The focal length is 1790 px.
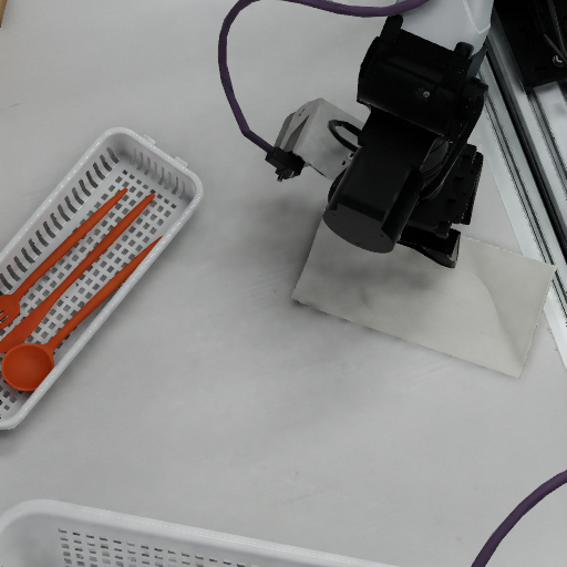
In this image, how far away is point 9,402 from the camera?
1464 millimetres

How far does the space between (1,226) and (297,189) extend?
0.832 ft

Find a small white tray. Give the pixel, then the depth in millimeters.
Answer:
(114, 141), 1517 millimeters

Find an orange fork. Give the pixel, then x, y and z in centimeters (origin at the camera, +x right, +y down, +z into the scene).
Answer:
(11, 307), at (-22.6, 2.0, 148.8)

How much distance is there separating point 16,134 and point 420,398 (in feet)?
1.37

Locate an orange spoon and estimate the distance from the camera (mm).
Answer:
(31,364), 1472 mm

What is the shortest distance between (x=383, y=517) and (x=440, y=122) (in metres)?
0.36

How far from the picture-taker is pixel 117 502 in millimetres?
1439

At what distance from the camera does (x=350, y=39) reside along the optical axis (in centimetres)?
157.8

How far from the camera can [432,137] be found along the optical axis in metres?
1.28

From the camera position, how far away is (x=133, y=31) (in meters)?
1.58

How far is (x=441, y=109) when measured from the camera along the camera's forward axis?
123.0 centimetres

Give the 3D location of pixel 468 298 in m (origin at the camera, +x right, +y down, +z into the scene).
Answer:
(0.154, 0.012, 1.490)

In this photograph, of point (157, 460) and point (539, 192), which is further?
point (539, 192)

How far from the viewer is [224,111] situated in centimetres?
155.6

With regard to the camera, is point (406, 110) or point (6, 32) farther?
point (6, 32)

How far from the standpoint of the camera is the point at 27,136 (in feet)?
5.08

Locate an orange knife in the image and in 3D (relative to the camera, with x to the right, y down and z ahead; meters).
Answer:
(34, 321), at (-0.206, 0.032, 1.484)

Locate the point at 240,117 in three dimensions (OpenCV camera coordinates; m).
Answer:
(-0.033, -0.129, 1.392)

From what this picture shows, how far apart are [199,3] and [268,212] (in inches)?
8.24

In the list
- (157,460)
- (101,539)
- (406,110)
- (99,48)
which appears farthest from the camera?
(99,48)
